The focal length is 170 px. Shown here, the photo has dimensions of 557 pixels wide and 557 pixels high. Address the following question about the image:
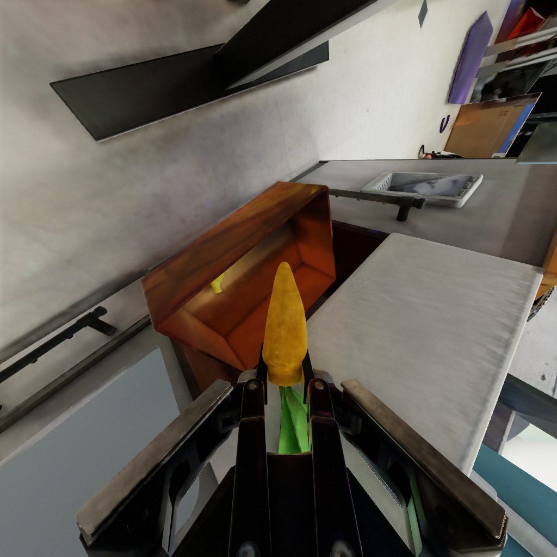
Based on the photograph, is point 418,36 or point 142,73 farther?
point 418,36

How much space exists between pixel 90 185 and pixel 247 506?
0.492 m

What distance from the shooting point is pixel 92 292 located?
384mm

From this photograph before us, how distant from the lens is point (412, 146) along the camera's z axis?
1.098m

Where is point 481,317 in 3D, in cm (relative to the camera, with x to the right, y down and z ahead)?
(19.0, 3.7, 16.1)

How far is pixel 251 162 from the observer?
0.488 meters

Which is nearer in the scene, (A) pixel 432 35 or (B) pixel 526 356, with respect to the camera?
(B) pixel 526 356

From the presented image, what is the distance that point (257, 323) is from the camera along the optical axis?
422 millimetres

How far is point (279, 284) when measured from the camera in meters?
0.159

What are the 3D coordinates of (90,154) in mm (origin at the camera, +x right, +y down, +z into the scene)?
(-331, -218, 303)

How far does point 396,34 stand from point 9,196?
1.206m

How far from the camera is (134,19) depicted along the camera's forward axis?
275 mm

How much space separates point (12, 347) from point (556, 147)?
74.4 cm

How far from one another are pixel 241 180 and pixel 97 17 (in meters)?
0.306

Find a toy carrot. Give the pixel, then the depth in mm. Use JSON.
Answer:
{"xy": [286, 361], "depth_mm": 117}

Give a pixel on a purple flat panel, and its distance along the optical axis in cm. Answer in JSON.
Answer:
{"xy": [455, 96], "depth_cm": 113.6}

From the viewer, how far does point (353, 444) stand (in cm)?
9.3

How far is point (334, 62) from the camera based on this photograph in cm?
52.4

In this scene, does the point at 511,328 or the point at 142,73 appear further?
the point at 142,73
